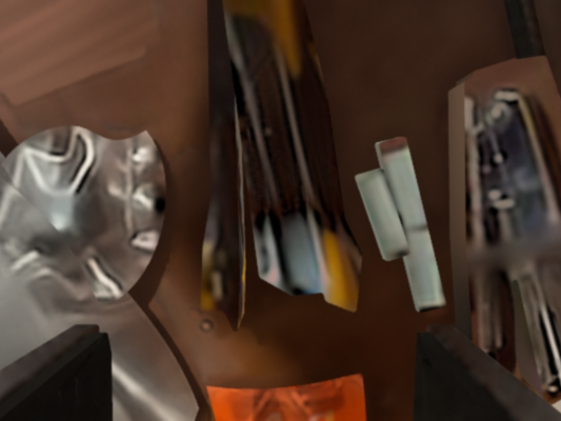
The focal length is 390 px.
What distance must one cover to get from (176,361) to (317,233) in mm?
63

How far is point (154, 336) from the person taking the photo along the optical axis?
12.4cm

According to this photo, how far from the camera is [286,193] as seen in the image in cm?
10.9

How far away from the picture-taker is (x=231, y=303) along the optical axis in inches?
4.43

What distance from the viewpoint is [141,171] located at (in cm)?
12.1

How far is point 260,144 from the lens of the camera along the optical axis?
0.356 feet

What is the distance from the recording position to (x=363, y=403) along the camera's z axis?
0.408ft

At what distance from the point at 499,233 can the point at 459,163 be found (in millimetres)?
23

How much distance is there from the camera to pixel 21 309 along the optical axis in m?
0.10

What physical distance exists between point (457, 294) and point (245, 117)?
0.09 meters

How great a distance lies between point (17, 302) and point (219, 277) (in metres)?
0.05

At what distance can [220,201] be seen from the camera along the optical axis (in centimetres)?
11.0

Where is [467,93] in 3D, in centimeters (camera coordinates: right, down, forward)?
(5.3, -3.3, 10.6)

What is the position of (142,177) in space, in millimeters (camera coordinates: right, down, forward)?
(-43, -10, 121)
